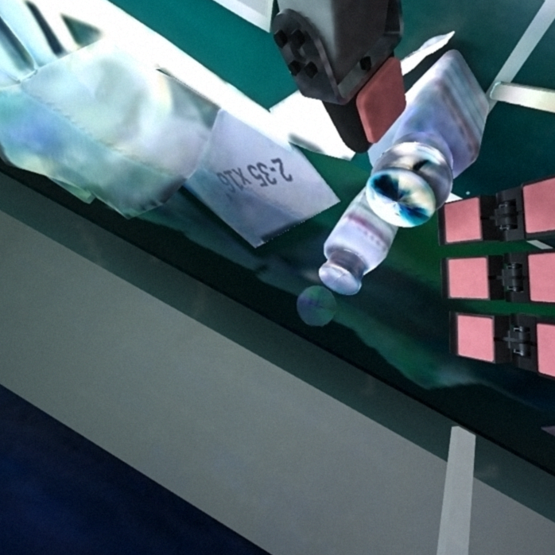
> what depth is the striped bottle at <420, 169> at
In cm, please. No need to be exact.
11 cm
> Depth reading at the surface at <145, 133>, in cm? No need to be exact.
33 cm
> Say how far the surface at <245, 254> is from the striped bottle at <420, 169>. In cm, please. No need to be exact.
44 cm
> Compute the depth of the surface at <514, 396> in camera coordinates. In cm, please. No need to be exact.
39 cm
